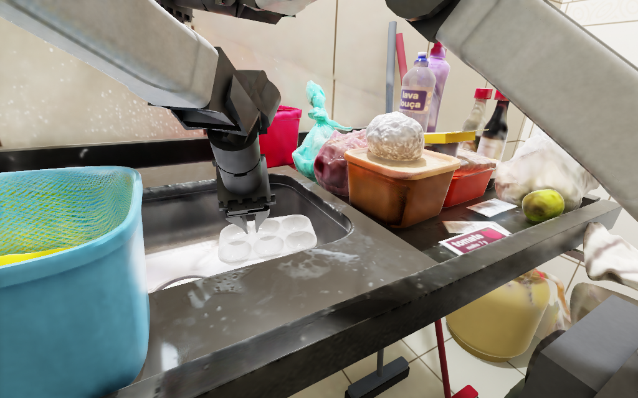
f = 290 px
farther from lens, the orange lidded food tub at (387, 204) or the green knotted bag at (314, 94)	green knotted bag
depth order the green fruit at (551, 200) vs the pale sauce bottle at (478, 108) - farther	pale sauce bottle
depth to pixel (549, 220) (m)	0.388
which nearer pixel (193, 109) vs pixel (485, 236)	pixel (193, 109)
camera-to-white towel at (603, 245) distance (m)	0.386
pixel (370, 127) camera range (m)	0.420
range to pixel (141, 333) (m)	0.185
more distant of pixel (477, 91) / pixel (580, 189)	pixel (477, 91)
